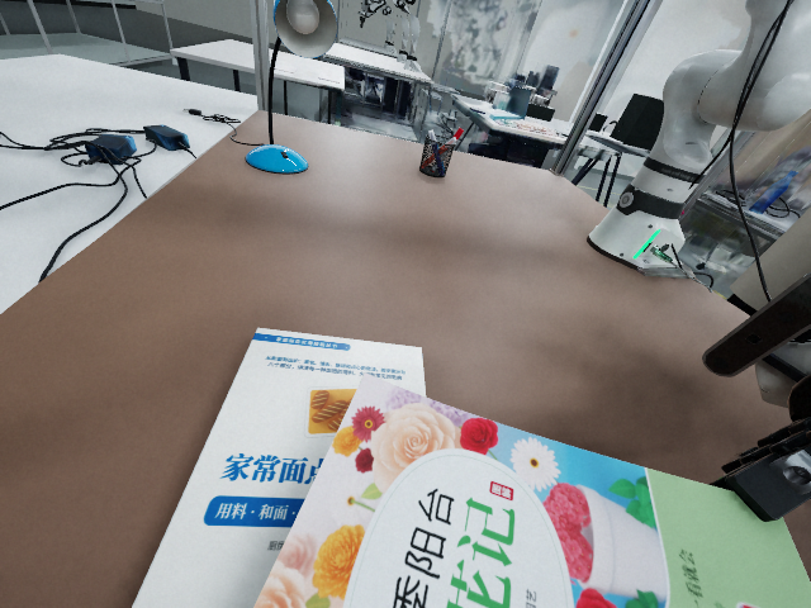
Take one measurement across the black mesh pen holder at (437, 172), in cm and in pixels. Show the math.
Real size ≈ 13.1 cm
Edge pixels: (429, 175), (442, 135)
Size in the image = √((442 − 429)² + (175 − 135)²) = 42 px
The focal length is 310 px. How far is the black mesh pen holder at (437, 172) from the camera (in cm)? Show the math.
Depth = focal length × real size / size in the image = 310 × 13.1 / 42 = 96.7 cm
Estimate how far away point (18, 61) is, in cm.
96.8
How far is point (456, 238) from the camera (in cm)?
66.0
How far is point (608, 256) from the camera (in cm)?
74.5
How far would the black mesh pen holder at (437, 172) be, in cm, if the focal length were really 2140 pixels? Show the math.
Depth = focal length × real size / size in the image = 2140 × 13.1 / 42 = 667.5 cm
